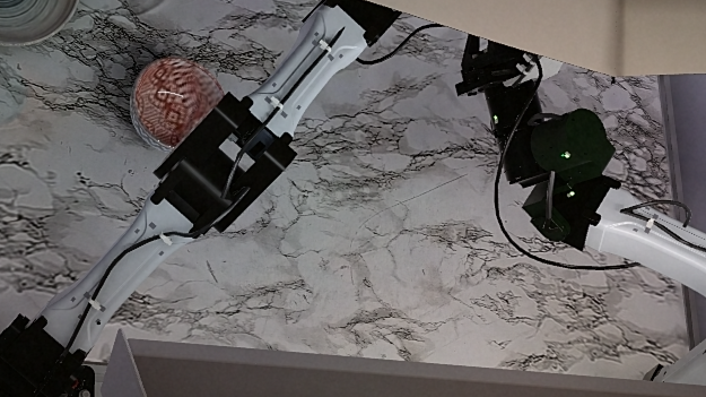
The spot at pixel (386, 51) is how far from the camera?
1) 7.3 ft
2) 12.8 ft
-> 1) 7.3 ft
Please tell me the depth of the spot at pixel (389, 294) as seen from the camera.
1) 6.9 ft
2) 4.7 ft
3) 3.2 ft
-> 1) 6.9 ft
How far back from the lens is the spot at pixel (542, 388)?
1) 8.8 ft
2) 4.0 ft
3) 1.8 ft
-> 2) 4.0 ft
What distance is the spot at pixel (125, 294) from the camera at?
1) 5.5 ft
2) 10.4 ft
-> 1) 5.5 ft
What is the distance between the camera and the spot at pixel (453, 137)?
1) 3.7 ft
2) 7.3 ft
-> 2) 7.3 ft
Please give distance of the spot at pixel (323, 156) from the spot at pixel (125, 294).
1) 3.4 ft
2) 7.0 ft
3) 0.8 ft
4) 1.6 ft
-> 4) 1.6 ft
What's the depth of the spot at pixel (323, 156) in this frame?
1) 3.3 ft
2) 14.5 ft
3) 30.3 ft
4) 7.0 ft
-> 4) 7.0 ft
